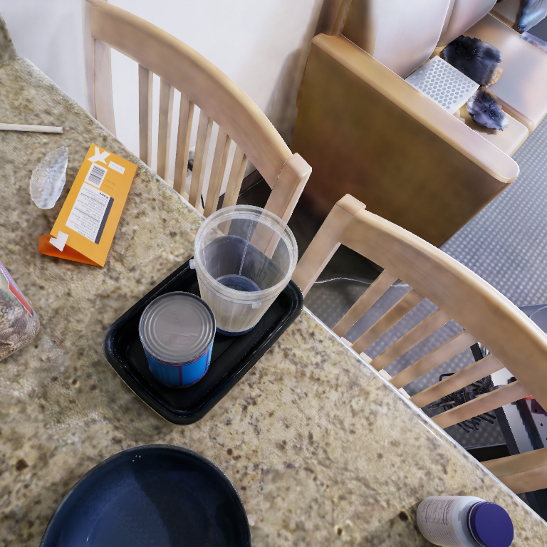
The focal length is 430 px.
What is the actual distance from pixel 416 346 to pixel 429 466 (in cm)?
118.9

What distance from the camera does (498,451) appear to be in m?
0.93

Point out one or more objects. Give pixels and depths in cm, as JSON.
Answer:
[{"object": "orange package", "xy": [92, 212], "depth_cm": 55.0}, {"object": "dark crumpled cloth", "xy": [493, 118], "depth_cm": 156.9}, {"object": "blue can", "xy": [176, 314], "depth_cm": 42.3}, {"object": "wooden chair", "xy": [496, 314], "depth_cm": 55.0}, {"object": "clear plastic container", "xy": [255, 243], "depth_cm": 48.7}]

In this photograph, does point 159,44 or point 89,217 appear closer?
point 89,217

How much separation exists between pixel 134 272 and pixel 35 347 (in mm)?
142

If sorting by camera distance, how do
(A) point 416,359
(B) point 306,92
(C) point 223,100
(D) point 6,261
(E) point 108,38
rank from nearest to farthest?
1. (D) point 6,261
2. (C) point 223,100
3. (E) point 108,38
4. (B) point 306,92
5. (A) point 416,359

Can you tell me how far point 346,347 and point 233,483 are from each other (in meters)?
0.21

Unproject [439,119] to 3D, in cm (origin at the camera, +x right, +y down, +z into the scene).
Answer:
(47.5, -44.2, 123.4)

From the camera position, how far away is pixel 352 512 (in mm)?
474

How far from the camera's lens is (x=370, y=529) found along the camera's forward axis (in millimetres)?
470

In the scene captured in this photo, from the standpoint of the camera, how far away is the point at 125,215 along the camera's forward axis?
591 millimetres

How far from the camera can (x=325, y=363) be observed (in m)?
0.55

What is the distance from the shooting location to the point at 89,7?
0.68m

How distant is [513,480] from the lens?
24.70 inches

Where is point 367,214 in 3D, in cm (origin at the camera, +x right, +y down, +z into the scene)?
(12.6, -7.9, 57.7)

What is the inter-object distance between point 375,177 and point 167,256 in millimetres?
1065

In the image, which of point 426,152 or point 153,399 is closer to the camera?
point 153,399

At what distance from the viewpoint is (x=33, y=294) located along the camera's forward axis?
1.707 ft
